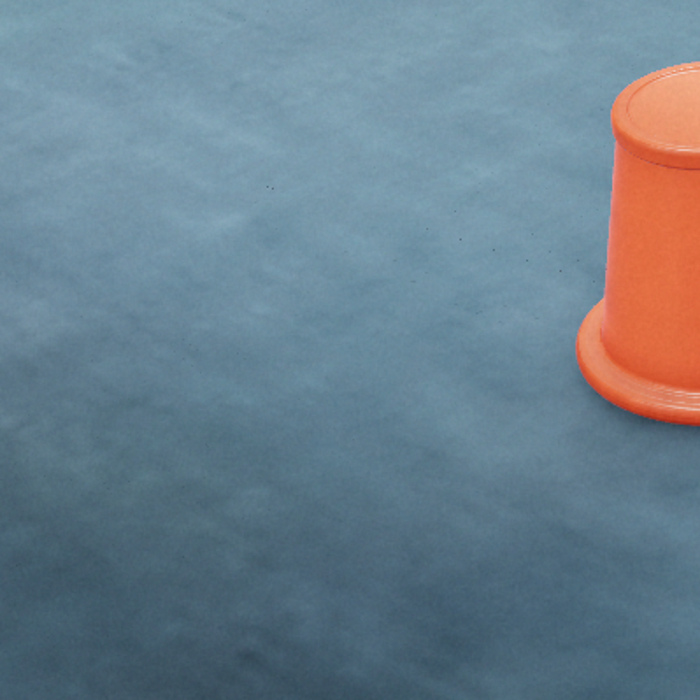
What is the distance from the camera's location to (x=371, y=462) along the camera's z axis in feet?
1.21

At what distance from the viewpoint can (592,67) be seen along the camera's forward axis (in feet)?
1.44

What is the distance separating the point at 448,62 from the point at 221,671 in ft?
0.42

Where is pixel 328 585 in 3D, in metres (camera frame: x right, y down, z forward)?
(-0.002, 0.023, 0.349)

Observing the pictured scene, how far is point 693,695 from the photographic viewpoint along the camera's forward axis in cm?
32.7

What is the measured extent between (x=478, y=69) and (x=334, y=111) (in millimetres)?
20

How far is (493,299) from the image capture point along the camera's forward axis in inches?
15.49

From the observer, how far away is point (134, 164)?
430 millimetres

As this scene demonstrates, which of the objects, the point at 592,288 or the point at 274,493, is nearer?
the point at 274,493

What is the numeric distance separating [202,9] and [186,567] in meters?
0.13

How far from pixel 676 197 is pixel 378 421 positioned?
0.135 feet

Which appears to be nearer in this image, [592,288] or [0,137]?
[592,288]

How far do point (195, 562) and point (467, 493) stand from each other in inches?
1.14

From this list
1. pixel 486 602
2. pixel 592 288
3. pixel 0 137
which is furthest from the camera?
pixel 0 137

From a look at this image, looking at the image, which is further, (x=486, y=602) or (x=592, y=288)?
(x=592, y=288)

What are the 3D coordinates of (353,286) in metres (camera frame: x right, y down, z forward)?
(0.000, -0.007, 0.399)

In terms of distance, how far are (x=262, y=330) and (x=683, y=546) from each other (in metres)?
0.07

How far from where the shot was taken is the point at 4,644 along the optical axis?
346 mm

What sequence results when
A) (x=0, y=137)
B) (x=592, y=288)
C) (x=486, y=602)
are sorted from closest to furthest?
(x=486, y=602) → (x=592, y=288) → (x=0, y=137)

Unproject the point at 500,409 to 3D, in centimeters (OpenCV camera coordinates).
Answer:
(1.6, 0.6, 37.3)

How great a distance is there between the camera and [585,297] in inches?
15.42

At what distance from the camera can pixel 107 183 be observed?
427mm

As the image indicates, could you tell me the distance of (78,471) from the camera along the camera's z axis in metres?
0.37
